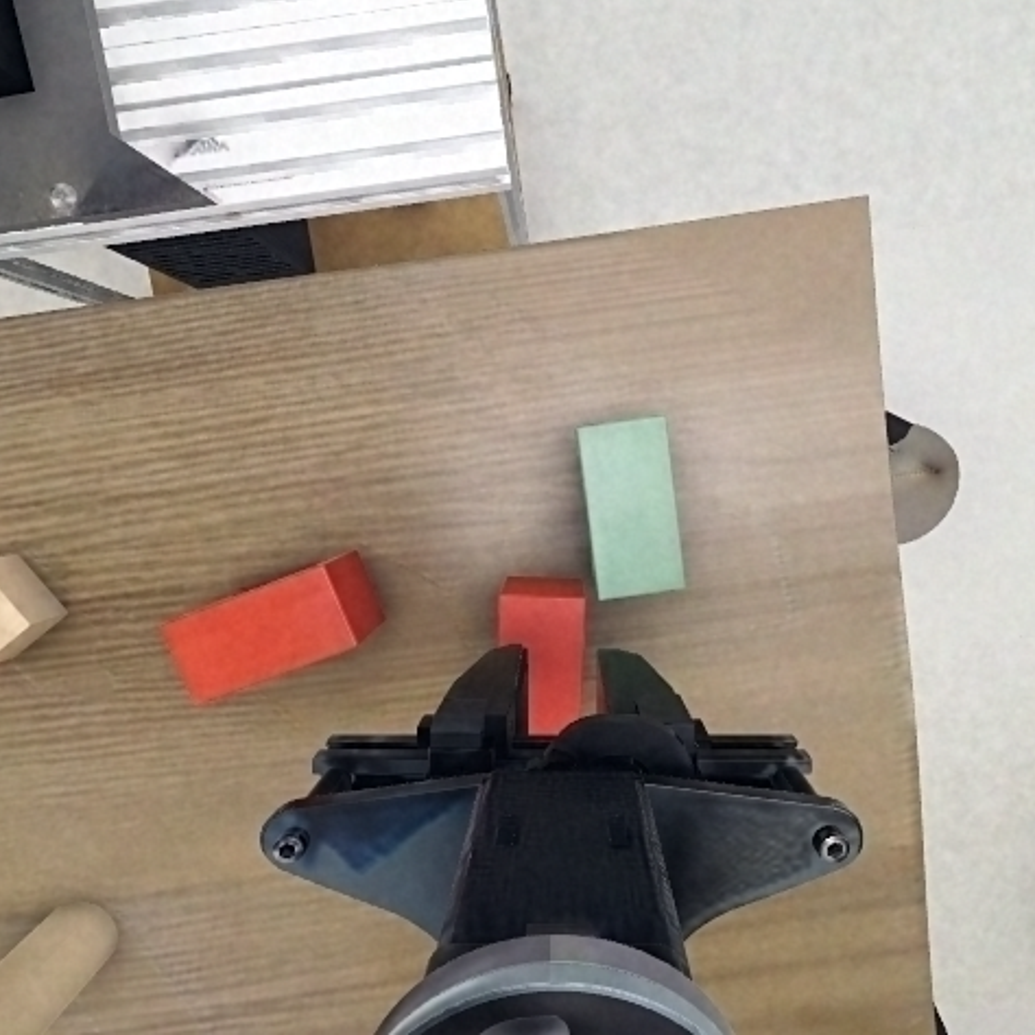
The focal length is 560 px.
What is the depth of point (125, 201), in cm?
20.6
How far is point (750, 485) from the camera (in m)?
0.216
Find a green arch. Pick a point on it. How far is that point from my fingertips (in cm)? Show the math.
Where the fingertips would meet: at (564, 684), depth ≈ 15.6 cm
Green arch: at (643, 531), depth ≈ 18.7 cm
Ahead = object depth − fingertip depth = 18.7 − 15.6 = 3.1 cm
Right of the fingertips ≈ 2.6 cm
Down from the fingertips ≈ -4.1 cm
Total distance = √(ahead² + right² + down²) = √(3.1² + 2.6² + (-4.1)²) = 5.8 cm
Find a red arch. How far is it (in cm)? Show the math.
Position in the image: (217, 656)
Opposite edges: (259, 587), (290, 670)
Apparent span = √((290 − 259)² + (670 − 587)²) = 89 px
Actual span ≈ 3.0 cm
Depth = focal length × actual span / apparent span = 560 × 3.0 / 89 = 18.9 cm
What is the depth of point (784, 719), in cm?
22.6
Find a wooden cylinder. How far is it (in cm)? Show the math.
Position in the image: (55, 946)
Opposite edges: (2, 958), (57, 1017)
Apparent span = √((57 − 2)² + (1017 − 958)²) = 81 px
Actual span ≈ 3.0 cm
Depth = focal length × actual span / apparent span = 560 × 3.0 / 81 = 20.7 cm
